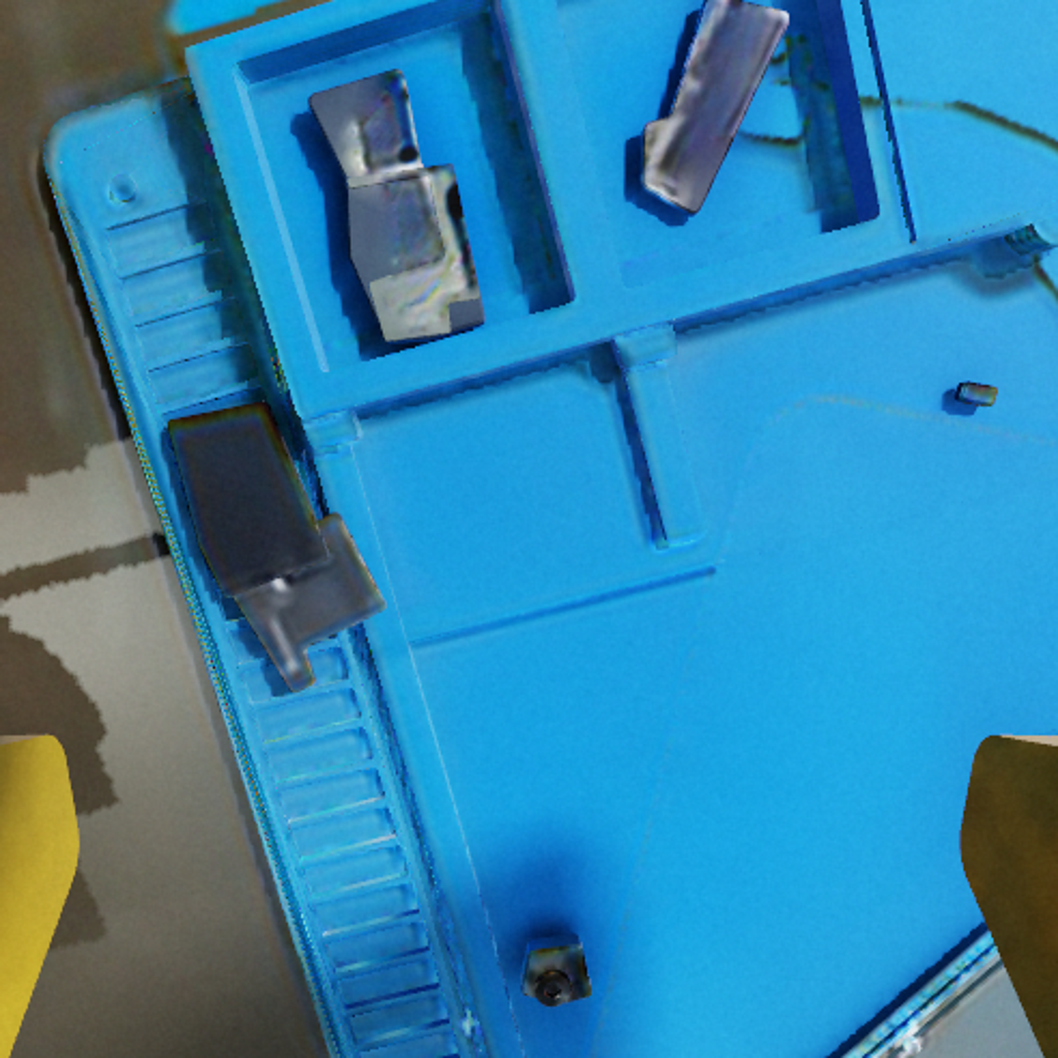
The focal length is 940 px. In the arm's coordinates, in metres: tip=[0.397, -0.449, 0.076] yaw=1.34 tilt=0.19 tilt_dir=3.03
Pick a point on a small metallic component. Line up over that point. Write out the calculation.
Small metallic component: at (740, 41)
Where the gripper would land: (515, 668)
Offset right in the picture ≈ 0.028 m
Offset up in the picture ≈ 0.084 m
Picture right, in the arm's axes = (cos(yaw), sin(yaw)) = (cos(1.34), sin(1.34)) = (0.229, 0.973)
Picture up, in the arm's axes = (-sin(yaw), cos(yaw)) = (-0.973, 0.229)
Move = offset right * picture right + offset up * picture up = 0.028 * (0.229, 0.973) + 0.084 * (-0.973, 0.229) = (-0.075, 0.046) m
Target = tip + move = (0.397, -0.449) + (-0.075, 0.046) = (0.322, -0.403) m
Length of the move = sqrt((-0.075)^2 + 0.046^2) = 0.088 m
Already lined up (within 0.02 m)? 0.088 >= 0.02, so no
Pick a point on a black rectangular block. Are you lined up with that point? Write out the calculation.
Black rectangular block: at (315, 573)
Where the gripper would land: (515, 668)
Offset right in the picture ≈ -0.029 m
Offset up in the picture ≈ 0.014 m
Picture right, in the arm's axes = (cos(yaw), sin(yaw)) = (cos(1.34), sin(1.34)) = (0.229, 0.973)
Picture up, in the arm's axes = (-sin(yaw), cos(yaw)) = (-0.973, 0.229)
Move = offset right * picture right + offset up * picture up = -0.029 * (0.229, 0.973) + 0.014 * (-0.973, 0.229) = (-0.020, -0.025) m
Target = tip + move = (0.397, -0.449) + (-0.020, -0.025) = (0.377, -0.474) m
Length of the move = sqrt((-0.020)^2 + (-0.025)^2) = 0.032 m
Lined up (within 0.02 m)? 0.032 >= 0.02, so no
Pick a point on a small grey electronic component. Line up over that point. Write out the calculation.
Small grey electronic component: at (381, 177)
Where the gripper would land: (515, 668)
Offset right in the picture ≈ -0.018 m
Offset up in the picture ≈ 0.067 m
Picture right, in the arm's axes = (cos(yaw), sin(yaw)) = (cos(1.34), sin(1.34)) = (0.229, 0.973)
Picture up, in the arm's axes = (-sin(yaw), cos(yaw)) = (-0.973, 0.229)
Move = offset right * picture right + offset up * picture up = -0.018 * (0.229, 0.973) + 0.067 * (-0.973, 0.229) = (-0.069, -0.002) m
Target = tip + move = (0.397, -0.449) + (-0.069, -0.002) = (0.328, -0.451) m
Length of the move = sqrt((-0.069)^2 + (-0.002)^2) = 0.069 m
Already lined up (within 0.02 m)? 0.069 >= 0.02, so no
